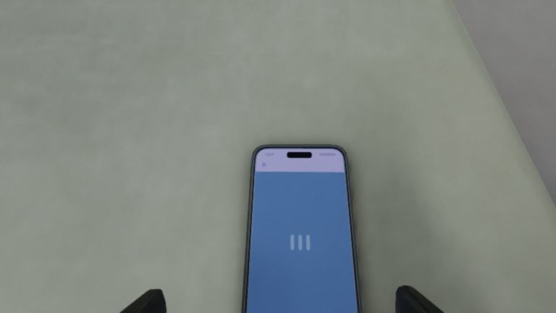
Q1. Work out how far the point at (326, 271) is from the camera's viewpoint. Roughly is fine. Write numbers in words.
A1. Six inches.

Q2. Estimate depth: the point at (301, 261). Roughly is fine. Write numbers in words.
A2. Six inches.

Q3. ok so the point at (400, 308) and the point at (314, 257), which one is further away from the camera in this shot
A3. The point at (314, 257).

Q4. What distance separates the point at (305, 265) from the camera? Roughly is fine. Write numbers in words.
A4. Six inches.

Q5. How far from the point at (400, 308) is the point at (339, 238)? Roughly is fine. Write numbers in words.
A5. Three inches.

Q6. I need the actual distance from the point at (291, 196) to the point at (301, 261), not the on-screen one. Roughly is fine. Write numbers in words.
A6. Two inches.

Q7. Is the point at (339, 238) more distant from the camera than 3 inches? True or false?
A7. True.

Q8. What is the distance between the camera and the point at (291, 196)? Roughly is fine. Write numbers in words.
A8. Seven inches.

